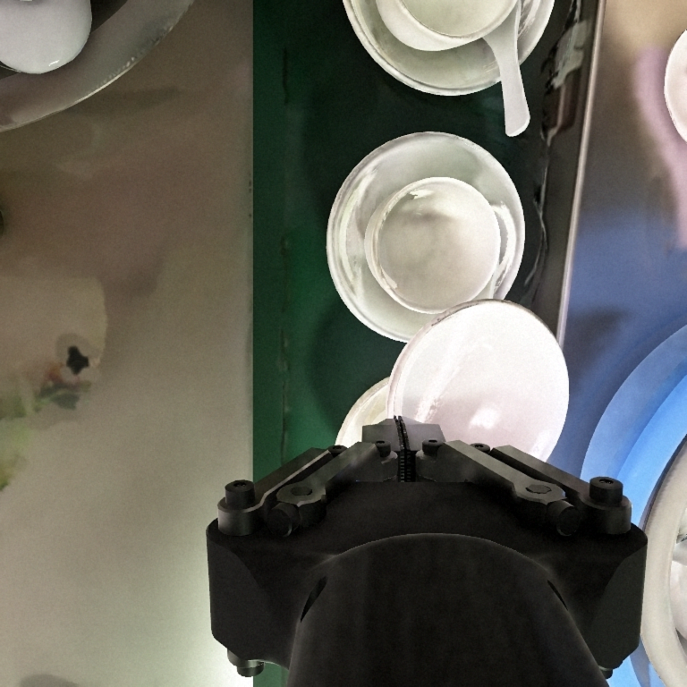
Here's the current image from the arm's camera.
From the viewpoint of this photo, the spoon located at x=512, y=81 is 286 millimetres away.
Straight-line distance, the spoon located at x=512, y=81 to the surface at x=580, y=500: 237 millimetres.
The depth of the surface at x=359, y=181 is 312 millimetres.
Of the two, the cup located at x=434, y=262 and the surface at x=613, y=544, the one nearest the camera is the surface at x=613, y=544.
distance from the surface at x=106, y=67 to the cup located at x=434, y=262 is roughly 214 millimetres
